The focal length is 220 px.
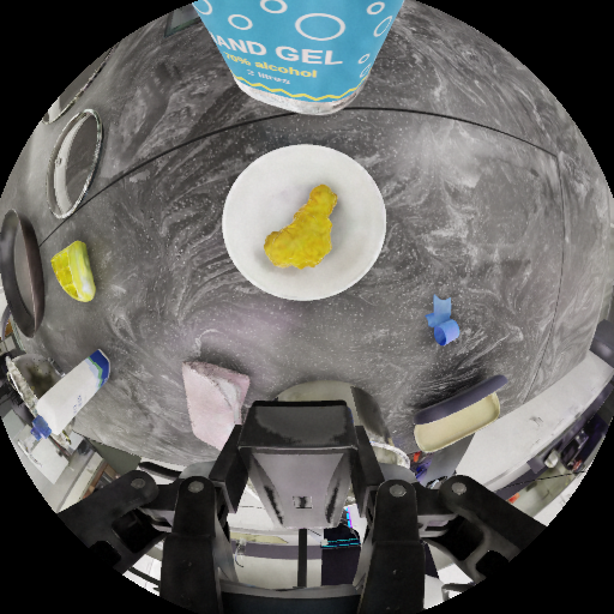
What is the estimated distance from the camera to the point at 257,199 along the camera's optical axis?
0.170 meters

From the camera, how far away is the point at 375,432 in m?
0.178

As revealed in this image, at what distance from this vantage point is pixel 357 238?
0.593 feet

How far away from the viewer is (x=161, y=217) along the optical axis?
0.186 m

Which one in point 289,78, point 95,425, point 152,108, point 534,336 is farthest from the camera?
point 95,425

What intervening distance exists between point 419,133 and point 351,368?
0.266m

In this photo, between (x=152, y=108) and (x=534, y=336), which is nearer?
(x=152, y=108)

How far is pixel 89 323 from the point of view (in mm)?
229

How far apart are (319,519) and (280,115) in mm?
327

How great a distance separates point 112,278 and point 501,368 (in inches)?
22.86

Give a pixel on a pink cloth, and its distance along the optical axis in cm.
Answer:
[206, 383], 21.8 cm

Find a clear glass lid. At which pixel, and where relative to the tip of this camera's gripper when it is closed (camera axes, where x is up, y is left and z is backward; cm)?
(74, 205), offset (19.7, 30.1, -6.4)

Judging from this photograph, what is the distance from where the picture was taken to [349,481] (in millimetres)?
80

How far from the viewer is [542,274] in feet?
0.664

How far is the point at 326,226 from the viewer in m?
0.164

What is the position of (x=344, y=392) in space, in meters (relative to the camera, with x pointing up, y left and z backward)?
(-0.090, -0.040, -0.221)

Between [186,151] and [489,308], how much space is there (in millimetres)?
393

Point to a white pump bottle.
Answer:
[72, 391]

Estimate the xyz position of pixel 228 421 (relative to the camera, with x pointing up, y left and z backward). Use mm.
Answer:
(-143, 98, -244)
